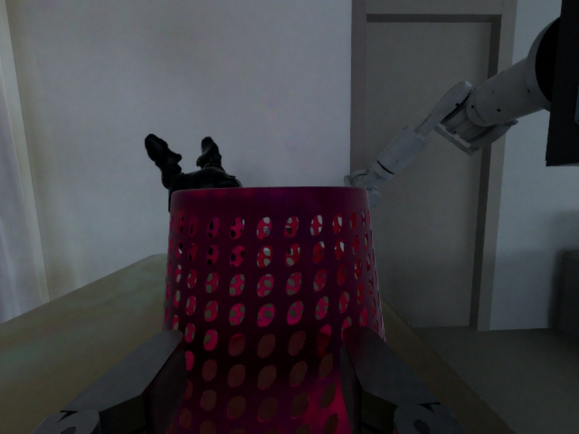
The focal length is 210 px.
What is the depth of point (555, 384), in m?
1.062
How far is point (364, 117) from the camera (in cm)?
131.0
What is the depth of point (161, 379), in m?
0.101
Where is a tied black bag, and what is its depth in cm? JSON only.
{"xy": [213, 163], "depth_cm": 65.0}
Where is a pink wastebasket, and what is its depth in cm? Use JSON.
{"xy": [315, 256], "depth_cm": 33.5}
